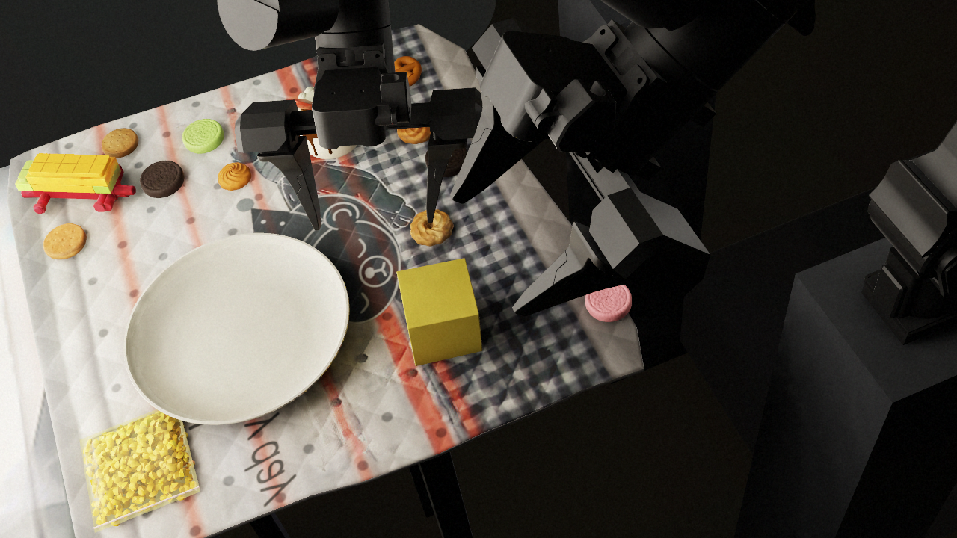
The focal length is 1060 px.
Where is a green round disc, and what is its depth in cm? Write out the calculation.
Location: (208, 131)
Opposite edges: (184, 145), (221, 127)
Size in the image = √((221 − 184)² + (145 − 127)²) = 41 px
Real size ≈ 4.1 cm
Distance from the camera = focal length × real size / size in the image = 1060 × 4.1 / 41 = 106.0 cm
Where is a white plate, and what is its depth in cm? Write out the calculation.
Location: (259, 294)
Opposite edges: (131, 381), (341, 276)
Size in the image = √((341 − 131)² + (381 − 276)²) = 235 px
Real size ≈ 19.6 cm
Distance from the camera = focal length × real size / size in the image = 1060 × 19.6 / 235 = 88.4 cm
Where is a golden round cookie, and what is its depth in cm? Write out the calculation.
Location: (60, 246)
Opposite edges: (44, 251), (84, 231)
Size in the image = √((84 − 44)² + (251 − 231)²) = 45 px
Real size ≈ 4.0 cm
Distance from the camera = focal length × real size / size in the image = 1060 × 4.0 / 45 = 94.2 cm
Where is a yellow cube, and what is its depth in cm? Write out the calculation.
Location: (429, 320)
Opposite edges: (432, 264), (450, 358)
Size in the image = √((450 − 432)² + (358 − 264)²) = 96 px
Real size ≈ 8.1 cm
Distance from the camera = focal length × real size / size in the image = 1060 × 8.1 / 96 = 89.4 cm
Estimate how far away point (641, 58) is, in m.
0.53
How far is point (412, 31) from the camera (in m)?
1.15
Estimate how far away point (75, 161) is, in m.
1.02
